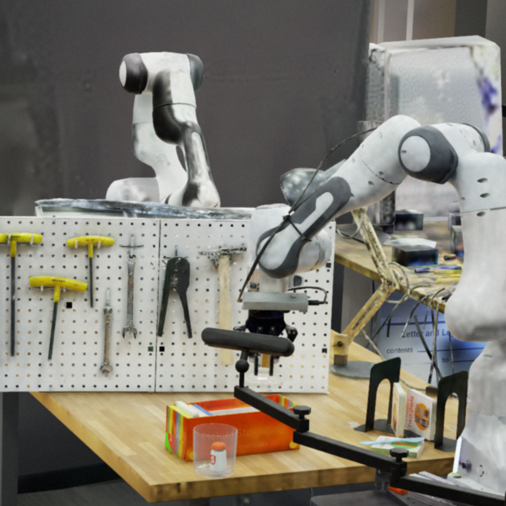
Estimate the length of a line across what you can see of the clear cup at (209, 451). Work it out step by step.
Real size: about 8.7 cm
Edge pixels: (193, 451), (236, 451)
Apparent size = 236 - 193 = 43 px
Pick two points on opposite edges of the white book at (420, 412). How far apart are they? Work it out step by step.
Real size: about 9.2 cm
Edge pixels: (419, 434), (422, 393)
Apparent size = sqrt((422 - 419)^2 + (434 - 393)^2) = 41 px
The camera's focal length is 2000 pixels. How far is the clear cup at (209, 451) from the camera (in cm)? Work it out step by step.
Depth = focal length * real size / apparent size = 2000 * 8.7 / 43 = 404.7 cm
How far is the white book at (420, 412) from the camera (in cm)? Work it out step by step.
Depth = focal length * real size / apparent size = 2000 * 9.2 / 41 = 448.8 cm
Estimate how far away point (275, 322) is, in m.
4.14
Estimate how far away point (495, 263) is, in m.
3.73
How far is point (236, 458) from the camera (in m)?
4.14
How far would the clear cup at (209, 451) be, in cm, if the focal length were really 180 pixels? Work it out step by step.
Depth = focal length * real size / apparent size = 180 * 8.7 / 43 = 36.4 cm
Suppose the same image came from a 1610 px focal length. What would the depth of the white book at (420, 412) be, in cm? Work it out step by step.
Depth = focal length * real size / apparent size = 1610 * 9.2 / 41 = 361.3 cm
